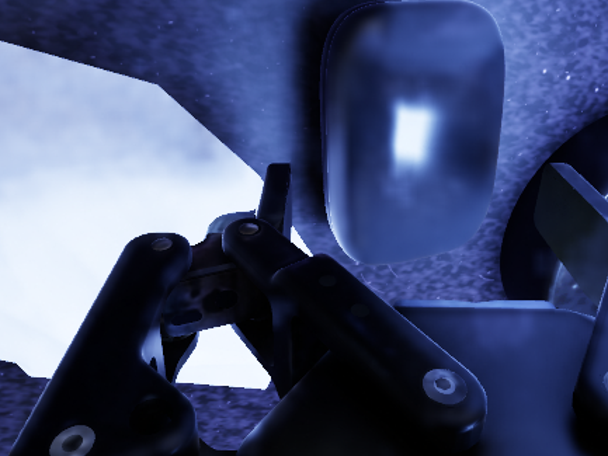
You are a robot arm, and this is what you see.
<question>How far away from the viewer does the black computer mouse at x=410, y=117 sit (cm)? A rough figure will do. Just the number.</question>
<answer>15</answer>
<question>How far into the scene is the surface at x=448, y=103, counting from the camera (cm)? A rough figure will do. Just the number.</question>
<answer>15</answer>
<question>I'm wondering how far the surface at x=412, y=310 is from the black computer mouse at x=410, y=117. (Unit: cm) A rough figure will do. Just the number.</question>
<answer>7</answer>
<question>is the surface at x=216, y=265 more distant from the lens than the surface at x=194, y=9
Yes or no?</question>
<answer>no</answer>
<question>which is nearer, the surface at x=260, y=173 or the surface at x=194, y=434</question>
<answer>surface at x=194, y=434</answer>
<question>Calculate the distance from the surface at x=448, y=103 to the surface at x=260, y=173. (Unit: cm) A rough figure will do. Just the number.</question>
<answer>7</answer>
<question>The surface at x=412, y=310 nearer to the lens than the surface at x=531, y=20? Yes or no?</question>
<answer>yes</answer>
